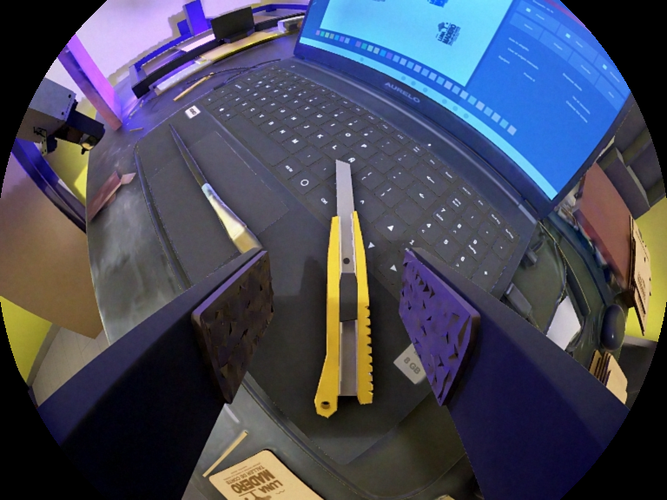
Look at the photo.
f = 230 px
### What's the spatial distance between the yellow utility knife @ (346, 362) and the paintbrush @ (245, 244)?
I'd say 3.5 in.

### Hey, which is nearer the camera, the yellow utility knife @ (346, 362) or the reddish-brown book @ (590, 213)?
The yellow utility knife, it seems.

### From where the camera sits, does the spot at (228, 320) lie nearer than the paintbrush @ (245, 244)? True or false?
True.

### Which is more close to camera, the spot at (236, 133) or the rectangular framed panel @ (235, 21)?
The spot at (236, 133) sits closer.

### Please estimate how far the rectangular framed panel @ (235, 21) lies from the reddish-brown book @ (590, 213).
Somewhere around 28.0 in.

### Checking: how far is the spot at (516, 119) from my camera right now?
It's roughly 5.0 in from the lens.

